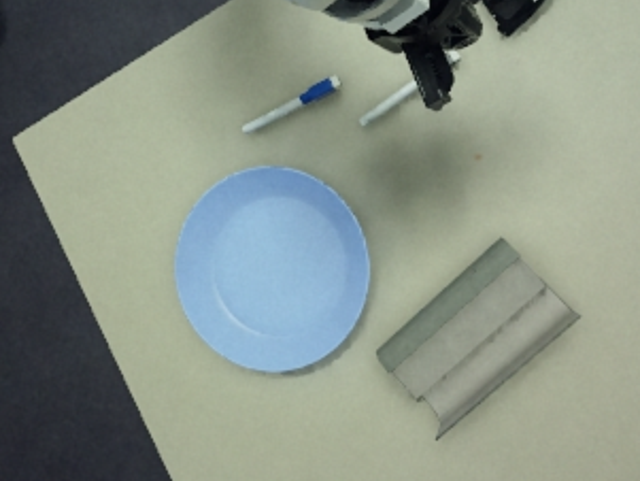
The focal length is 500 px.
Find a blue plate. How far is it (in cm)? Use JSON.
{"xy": [237, 290], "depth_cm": 49.2}
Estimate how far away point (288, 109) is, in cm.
47.4
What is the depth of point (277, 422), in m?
0.489
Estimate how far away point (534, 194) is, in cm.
44.2
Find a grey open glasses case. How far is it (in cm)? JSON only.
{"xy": [468, 305], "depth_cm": 42.7}
